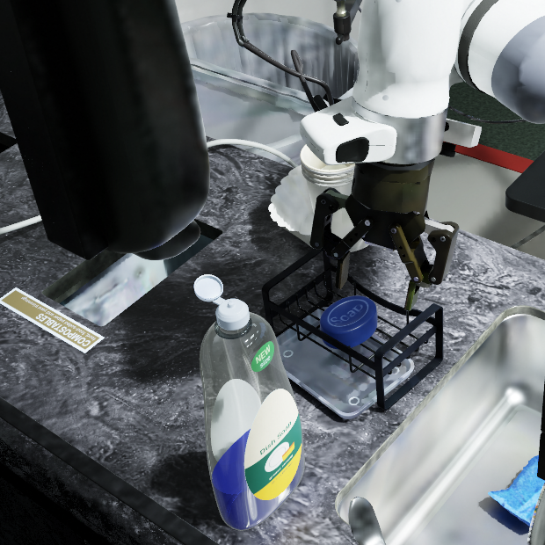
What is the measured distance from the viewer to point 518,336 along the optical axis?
4.137ft

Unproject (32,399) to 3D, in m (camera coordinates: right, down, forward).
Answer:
(-0.288, 0.152, 1.204)

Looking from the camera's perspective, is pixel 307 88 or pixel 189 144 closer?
pixel 189 144

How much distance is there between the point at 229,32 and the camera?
87.56 inches

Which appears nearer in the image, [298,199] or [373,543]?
[373,543]

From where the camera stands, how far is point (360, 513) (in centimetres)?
90.2

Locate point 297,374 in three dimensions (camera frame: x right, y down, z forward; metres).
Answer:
(0.029, 0.120, 1.181)

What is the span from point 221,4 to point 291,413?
160.2 centimetres

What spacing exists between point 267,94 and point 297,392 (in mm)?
904

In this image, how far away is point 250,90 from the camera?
1951 millimetres

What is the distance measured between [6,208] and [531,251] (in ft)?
4.94

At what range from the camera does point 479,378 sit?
4.069 feet

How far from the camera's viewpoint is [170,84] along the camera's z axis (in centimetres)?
65.3

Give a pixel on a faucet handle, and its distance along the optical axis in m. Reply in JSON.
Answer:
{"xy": [368, 524], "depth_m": 0.907}

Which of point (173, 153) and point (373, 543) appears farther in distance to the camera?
point (373, 543)

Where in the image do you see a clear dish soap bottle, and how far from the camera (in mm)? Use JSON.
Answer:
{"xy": [257, 448], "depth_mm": 955}

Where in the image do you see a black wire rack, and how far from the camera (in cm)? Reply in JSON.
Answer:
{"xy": [376, 373], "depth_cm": 109.1}

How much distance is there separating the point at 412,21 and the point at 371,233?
23.0cm

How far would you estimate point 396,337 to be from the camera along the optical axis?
1.09 metres

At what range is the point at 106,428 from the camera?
1154 millimetres
